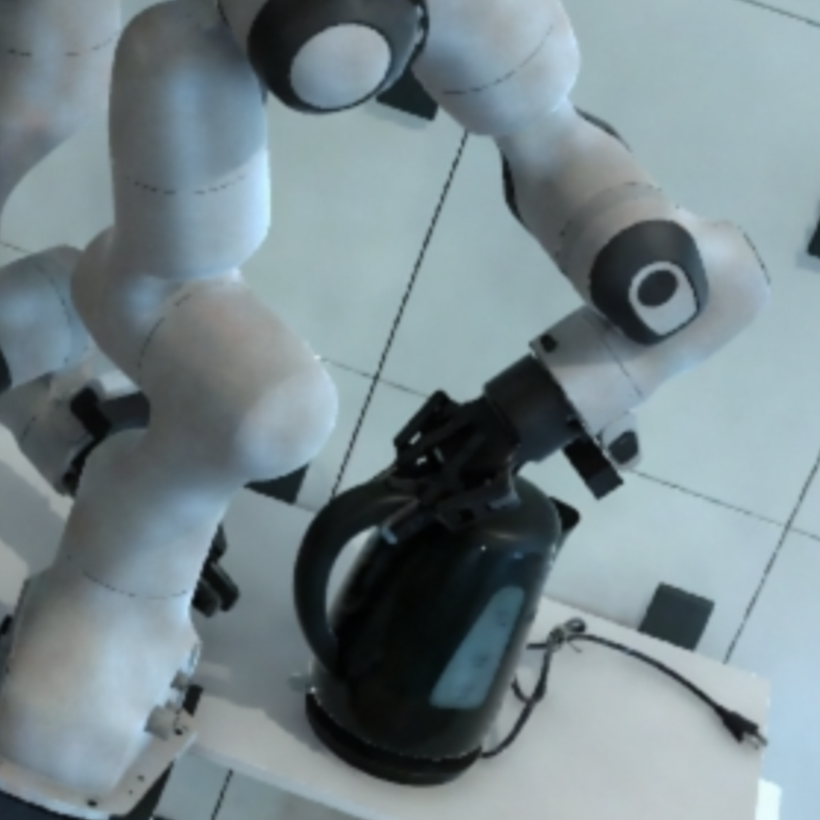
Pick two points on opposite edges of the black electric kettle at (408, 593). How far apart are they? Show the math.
Physical size ≈ 19.9 cm
Edges: (299, 549), (526, 642)
Apparent size = √((526 - 299)² + (642 - 549)²) = 245 px
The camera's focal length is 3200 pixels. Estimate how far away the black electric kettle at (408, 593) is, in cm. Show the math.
Depth = focal length · physical size / apparent size = 3200 · 19.9 / 245 = 259.9 cm
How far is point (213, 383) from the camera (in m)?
2.280
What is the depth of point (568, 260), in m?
2.374
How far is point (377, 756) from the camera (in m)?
2.559
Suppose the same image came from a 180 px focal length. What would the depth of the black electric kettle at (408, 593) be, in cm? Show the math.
Depth = focal length · physical size / apparent size = 180 · 19.9 / 245 = 14.6 cm
